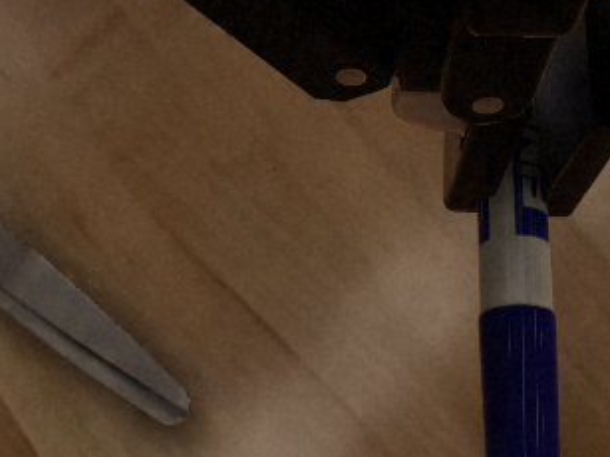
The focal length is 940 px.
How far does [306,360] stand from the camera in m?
0.21

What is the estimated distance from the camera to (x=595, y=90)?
13.4 cm

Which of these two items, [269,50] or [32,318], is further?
[32,318]

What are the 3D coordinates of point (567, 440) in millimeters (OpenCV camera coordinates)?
(57, 46, 207)

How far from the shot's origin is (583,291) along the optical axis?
0.22 meters

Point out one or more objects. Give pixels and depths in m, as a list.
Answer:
- scissors [18,271]: 0.214 m
- marker [507,257]: 0.152 m

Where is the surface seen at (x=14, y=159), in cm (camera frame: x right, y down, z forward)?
(-7.3, -1.7, 23.4)

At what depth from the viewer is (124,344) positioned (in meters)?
0.21

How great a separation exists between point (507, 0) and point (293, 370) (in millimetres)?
132

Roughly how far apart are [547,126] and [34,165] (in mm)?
132

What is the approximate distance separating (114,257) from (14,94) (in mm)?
53

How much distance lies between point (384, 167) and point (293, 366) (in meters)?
0.05

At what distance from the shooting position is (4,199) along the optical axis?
23.1 centimetres

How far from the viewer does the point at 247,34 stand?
11.1cm

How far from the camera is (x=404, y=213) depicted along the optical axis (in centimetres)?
22.7

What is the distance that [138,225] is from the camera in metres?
0.23
